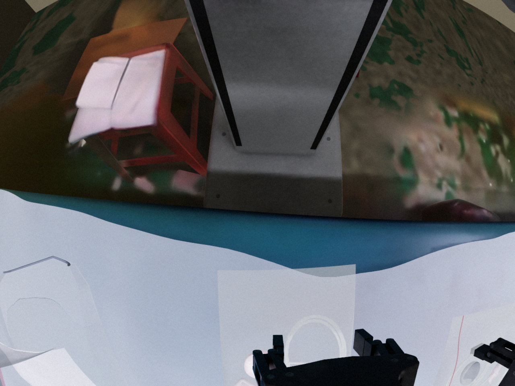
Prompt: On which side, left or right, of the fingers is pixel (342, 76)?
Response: right

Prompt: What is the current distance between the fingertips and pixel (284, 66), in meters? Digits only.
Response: 0.333

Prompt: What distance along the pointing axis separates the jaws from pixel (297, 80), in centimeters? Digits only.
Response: 12.4

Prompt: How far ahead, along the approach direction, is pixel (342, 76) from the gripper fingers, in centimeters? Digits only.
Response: 10.4

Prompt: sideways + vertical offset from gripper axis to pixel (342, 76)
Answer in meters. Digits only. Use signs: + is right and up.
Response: (0.074, 0.314)

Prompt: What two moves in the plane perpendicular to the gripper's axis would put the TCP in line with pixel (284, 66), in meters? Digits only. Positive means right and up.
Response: (-0.014, 0.319)

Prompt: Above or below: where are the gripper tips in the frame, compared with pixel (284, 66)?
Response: below

